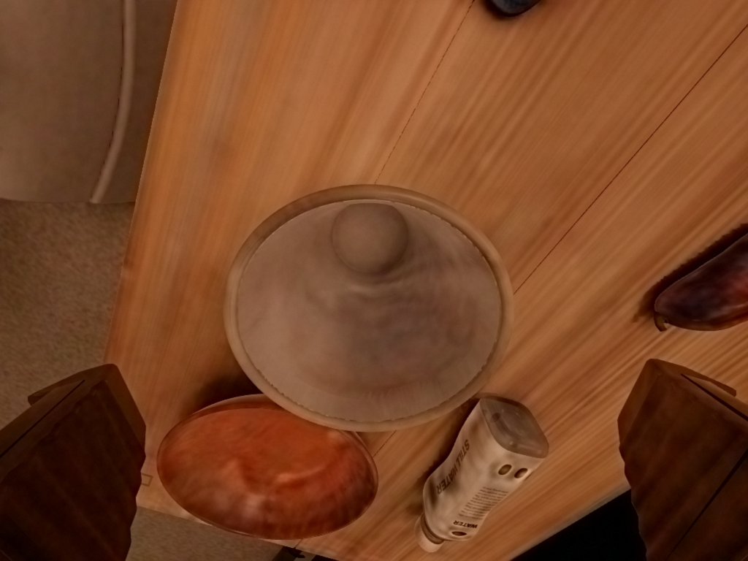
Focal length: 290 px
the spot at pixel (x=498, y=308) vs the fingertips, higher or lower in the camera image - Higher
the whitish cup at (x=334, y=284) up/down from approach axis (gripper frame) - 0.8 in down
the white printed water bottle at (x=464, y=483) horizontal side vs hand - Right
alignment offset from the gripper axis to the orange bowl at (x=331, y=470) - 2.0 in left, 10.5 in down
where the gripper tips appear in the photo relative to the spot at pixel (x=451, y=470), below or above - Above
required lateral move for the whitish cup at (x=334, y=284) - Left
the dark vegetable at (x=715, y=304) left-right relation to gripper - Right
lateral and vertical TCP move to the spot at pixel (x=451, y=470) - 3.2 in right, 9.8 in down
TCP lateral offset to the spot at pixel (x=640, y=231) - 8.1 in right
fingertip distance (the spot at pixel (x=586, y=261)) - 8.8 in
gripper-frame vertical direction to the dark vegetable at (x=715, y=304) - Down
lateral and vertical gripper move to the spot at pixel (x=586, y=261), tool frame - 6.7 in right, 0.7 in down
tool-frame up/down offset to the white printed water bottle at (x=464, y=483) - 9.1 in down
